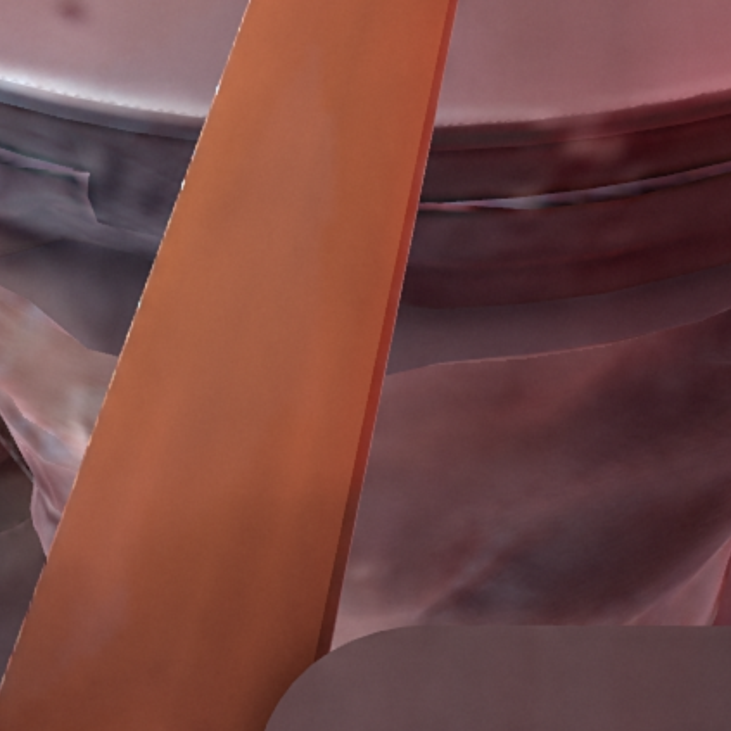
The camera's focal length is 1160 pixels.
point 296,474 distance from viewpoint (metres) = 0.10
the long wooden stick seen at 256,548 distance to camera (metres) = 0.10
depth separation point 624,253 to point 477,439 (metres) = 0.09
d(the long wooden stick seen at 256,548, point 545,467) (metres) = 0.23
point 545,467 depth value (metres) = 0.32
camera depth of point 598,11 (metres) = 0.19
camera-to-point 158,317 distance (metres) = 0.11
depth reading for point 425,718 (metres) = 0.07
